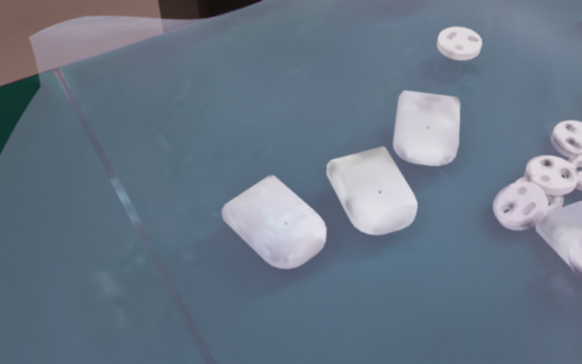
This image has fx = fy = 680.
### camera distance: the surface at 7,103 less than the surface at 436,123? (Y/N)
N

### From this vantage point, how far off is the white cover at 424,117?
24.2 cm

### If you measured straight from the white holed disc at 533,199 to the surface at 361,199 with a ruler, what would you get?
6.0 cm

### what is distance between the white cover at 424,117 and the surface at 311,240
6.7 cm

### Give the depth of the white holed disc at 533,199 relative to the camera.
22.9 cm

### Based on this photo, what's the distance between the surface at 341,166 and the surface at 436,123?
4.0 cm

